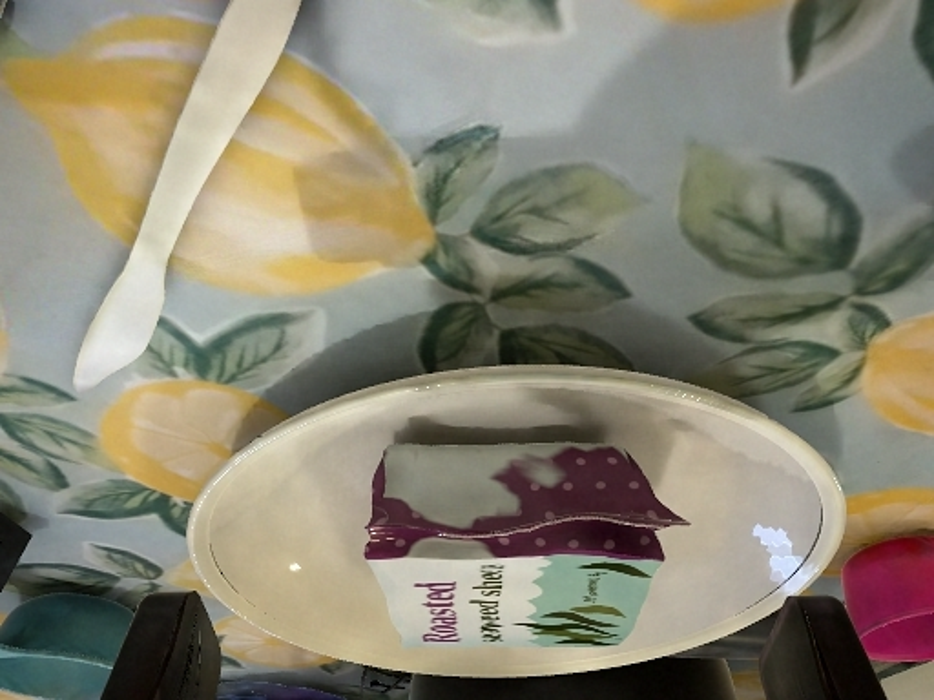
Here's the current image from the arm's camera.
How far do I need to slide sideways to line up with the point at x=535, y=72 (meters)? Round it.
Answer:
right 0.01
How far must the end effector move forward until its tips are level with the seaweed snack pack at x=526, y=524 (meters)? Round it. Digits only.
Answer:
0.06
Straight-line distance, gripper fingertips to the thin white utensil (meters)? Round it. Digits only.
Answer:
0.12
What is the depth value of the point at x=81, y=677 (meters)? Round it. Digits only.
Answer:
0.36
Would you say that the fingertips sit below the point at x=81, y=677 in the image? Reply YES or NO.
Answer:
NO
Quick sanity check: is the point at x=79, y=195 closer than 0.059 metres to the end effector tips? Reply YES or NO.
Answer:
NO
